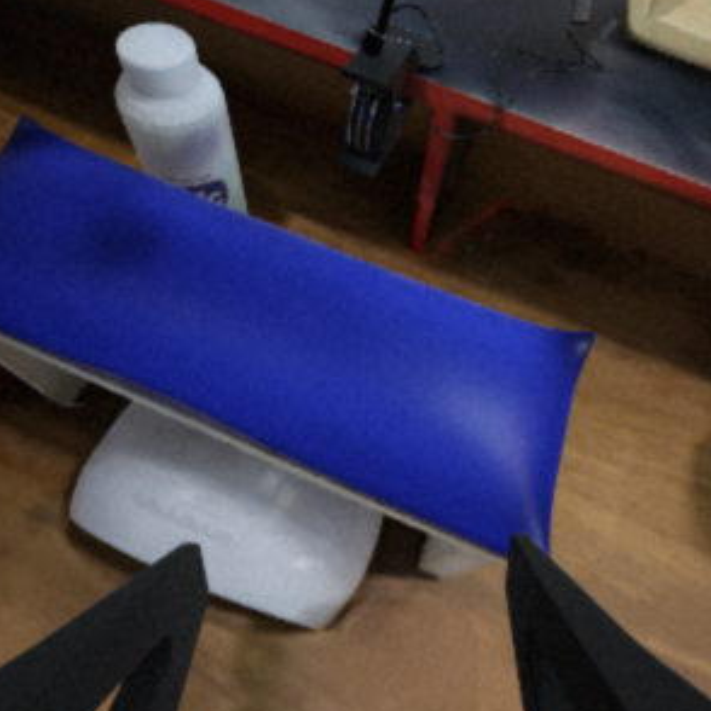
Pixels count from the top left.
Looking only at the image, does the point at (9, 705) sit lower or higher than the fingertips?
The point at (9, 705) is lower in the image.
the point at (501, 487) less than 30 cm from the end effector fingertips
yes
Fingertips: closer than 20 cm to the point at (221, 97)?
no
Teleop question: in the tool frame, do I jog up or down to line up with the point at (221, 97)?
Shift up.
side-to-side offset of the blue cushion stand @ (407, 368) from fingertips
It's 1.1 cm to the right.
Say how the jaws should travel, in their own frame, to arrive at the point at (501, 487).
Move the gripper 4.7 cm to the right, 4.6 cm down and 8.0 cm forward.
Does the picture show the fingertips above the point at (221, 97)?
No.
